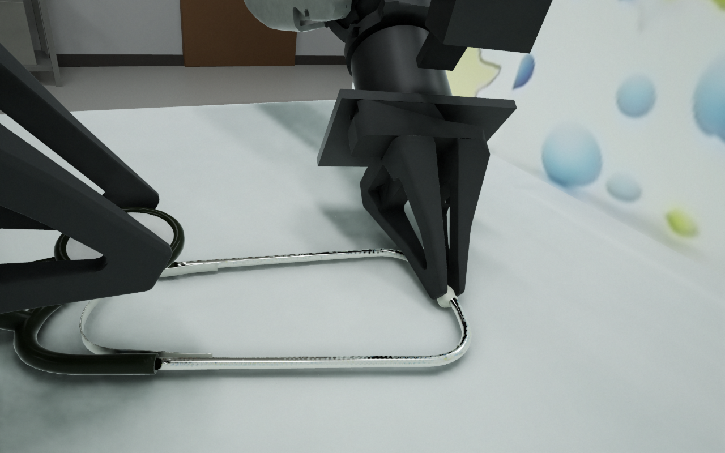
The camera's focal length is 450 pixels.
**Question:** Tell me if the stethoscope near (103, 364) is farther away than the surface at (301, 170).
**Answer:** No

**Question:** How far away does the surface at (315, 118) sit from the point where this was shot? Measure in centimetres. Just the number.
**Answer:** 46.5

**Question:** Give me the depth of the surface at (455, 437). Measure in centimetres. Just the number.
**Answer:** 16.9

